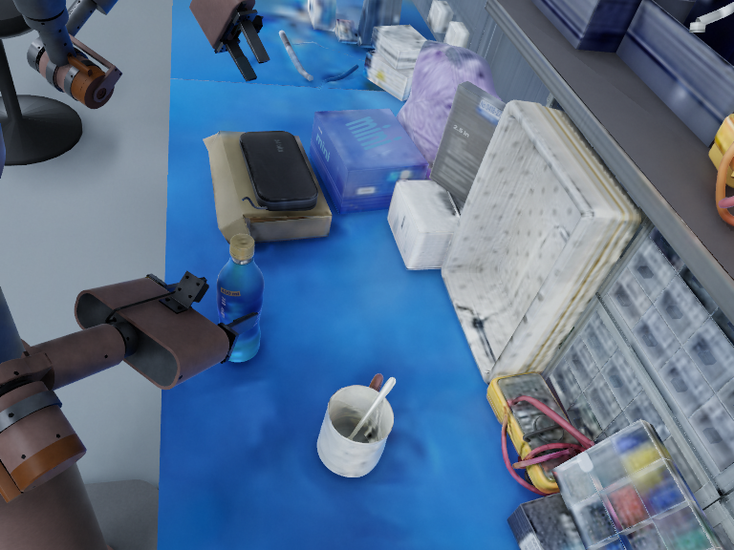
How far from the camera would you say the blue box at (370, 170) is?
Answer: about 1055 mm
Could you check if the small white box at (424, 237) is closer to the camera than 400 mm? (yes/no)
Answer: no
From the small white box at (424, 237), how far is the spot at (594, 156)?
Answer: about 317 mm
